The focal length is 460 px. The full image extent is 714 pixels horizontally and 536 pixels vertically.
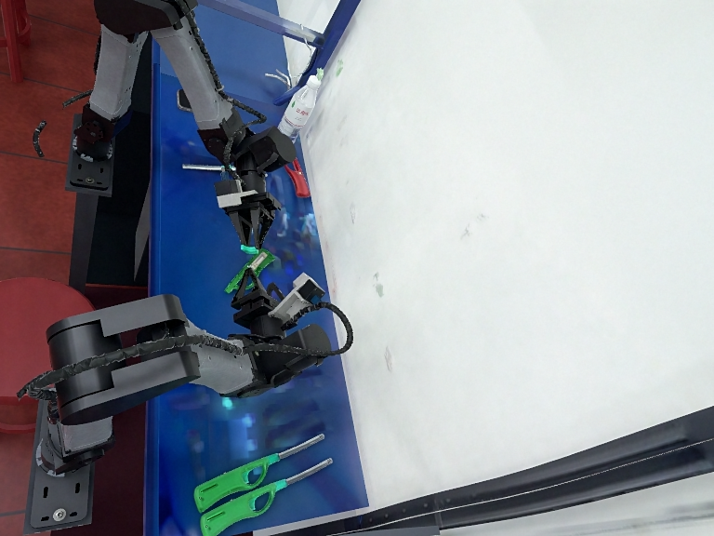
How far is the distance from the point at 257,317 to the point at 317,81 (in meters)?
0.699

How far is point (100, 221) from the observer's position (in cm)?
172.0

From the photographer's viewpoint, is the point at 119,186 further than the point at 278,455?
Yes

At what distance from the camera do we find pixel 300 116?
124.2 centimetres

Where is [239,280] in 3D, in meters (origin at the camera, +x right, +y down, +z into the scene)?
(-0.258, 0.028, 1.019)

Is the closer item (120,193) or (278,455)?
(278,455)

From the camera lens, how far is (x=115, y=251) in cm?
169.1

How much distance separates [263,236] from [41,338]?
58.9 centimetres

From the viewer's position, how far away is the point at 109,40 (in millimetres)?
771

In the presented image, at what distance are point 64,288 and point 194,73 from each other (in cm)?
66.7

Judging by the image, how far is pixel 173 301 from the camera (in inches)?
18.96

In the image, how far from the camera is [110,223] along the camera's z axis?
1.734 m

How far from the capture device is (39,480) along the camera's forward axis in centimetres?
68.2

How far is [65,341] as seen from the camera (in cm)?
43.5

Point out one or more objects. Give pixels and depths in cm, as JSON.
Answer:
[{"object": "clear water bottle", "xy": [288, 121], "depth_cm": 125.9}, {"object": "stool", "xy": [18, 8], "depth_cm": 180.8}, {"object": "green lighter casing", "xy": [267, 261], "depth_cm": 109.0}, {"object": "red shell", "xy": [299, 181], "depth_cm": 125.4}]

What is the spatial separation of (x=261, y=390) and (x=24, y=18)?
199.5cm

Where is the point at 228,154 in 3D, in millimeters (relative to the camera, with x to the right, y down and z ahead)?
(-221, -195, 798)

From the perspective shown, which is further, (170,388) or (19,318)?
(19,318)
